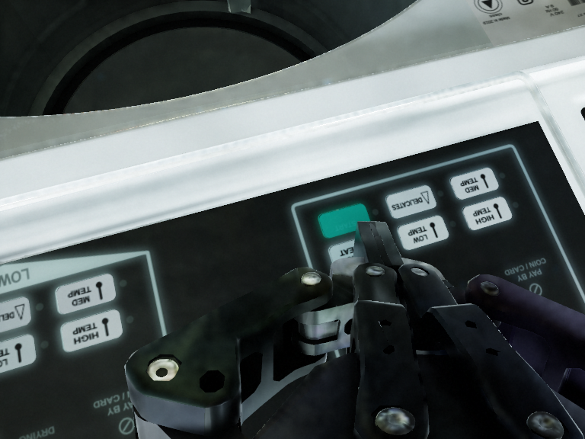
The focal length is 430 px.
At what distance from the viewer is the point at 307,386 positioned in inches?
3.49

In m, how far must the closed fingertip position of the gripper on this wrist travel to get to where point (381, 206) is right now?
0.04

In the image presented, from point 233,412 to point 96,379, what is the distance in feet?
0.39

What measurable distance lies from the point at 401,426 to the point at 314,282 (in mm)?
52

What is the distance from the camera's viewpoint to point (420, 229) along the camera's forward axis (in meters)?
0.20

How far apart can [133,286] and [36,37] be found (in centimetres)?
77.8

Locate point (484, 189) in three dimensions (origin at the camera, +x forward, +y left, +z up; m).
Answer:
(0.212, -0.094, 0.015)

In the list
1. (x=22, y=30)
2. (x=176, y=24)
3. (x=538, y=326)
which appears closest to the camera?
(x=538, y=326)

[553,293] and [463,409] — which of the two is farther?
[553,293]

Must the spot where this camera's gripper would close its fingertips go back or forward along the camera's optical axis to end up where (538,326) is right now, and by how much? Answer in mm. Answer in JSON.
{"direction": "back", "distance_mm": 64}

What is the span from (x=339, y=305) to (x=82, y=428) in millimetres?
122

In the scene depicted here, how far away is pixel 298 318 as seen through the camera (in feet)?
0.39

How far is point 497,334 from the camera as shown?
0.09m

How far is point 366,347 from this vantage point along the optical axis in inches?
3.48

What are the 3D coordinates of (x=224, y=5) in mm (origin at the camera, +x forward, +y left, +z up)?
(924, 145, 454)

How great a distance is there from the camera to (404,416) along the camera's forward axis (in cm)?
7.1

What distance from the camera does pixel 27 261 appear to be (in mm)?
186

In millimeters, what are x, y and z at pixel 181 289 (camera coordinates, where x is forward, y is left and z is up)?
(188, 48, -30)

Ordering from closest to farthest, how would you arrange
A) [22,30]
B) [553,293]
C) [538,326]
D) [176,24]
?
[538,326] < [553,293] < [22,30] < [176,24]

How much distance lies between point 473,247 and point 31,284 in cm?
19.6

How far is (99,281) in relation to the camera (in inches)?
7.32

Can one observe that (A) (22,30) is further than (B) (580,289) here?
Yes

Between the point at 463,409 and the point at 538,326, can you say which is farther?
the point at 538,326

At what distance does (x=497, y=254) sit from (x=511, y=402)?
0.14m

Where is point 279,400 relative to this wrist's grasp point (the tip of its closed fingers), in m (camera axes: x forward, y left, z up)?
(0.007, 0.035, -0.064)

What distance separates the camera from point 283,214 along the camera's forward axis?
20.1cm

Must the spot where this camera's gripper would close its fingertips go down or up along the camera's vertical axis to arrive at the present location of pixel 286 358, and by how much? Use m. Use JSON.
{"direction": "down", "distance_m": 0.029}
